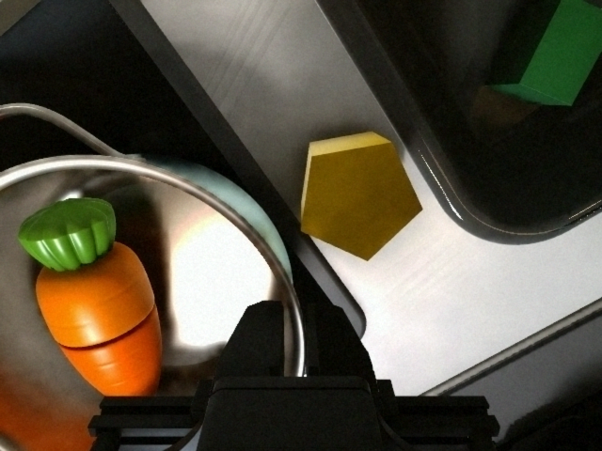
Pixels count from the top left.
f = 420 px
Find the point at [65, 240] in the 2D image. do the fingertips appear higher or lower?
lower
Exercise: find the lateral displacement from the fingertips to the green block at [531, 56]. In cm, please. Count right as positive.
+10.0
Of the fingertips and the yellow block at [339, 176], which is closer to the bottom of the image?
the fingertips
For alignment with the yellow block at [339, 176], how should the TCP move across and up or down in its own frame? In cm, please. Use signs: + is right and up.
(+1.4, +5.2)
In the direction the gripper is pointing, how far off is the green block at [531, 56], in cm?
7.2
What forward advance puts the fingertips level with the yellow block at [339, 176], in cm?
0.8
